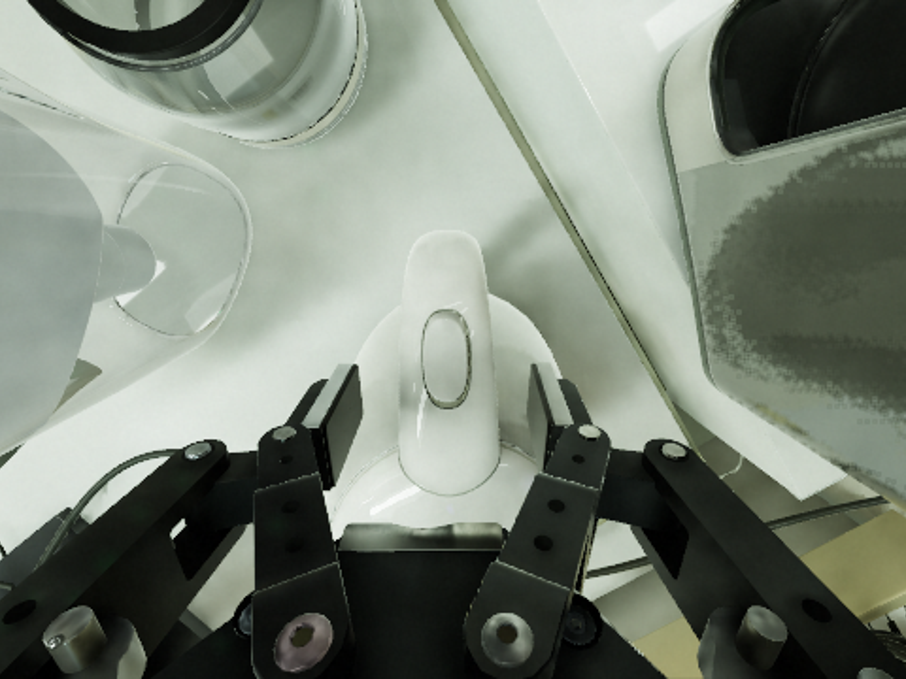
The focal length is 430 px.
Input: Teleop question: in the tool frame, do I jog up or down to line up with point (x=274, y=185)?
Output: up
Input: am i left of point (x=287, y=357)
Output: No.
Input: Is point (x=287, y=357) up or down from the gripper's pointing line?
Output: down
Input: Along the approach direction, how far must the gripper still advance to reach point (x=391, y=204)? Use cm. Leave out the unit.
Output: 23.6
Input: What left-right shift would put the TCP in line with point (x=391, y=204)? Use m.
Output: left 0.056
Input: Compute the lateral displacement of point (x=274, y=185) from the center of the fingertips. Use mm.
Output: left 151
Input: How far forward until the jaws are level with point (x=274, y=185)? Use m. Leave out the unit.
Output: 0.238
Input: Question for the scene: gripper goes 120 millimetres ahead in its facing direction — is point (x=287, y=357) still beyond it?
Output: Yes.
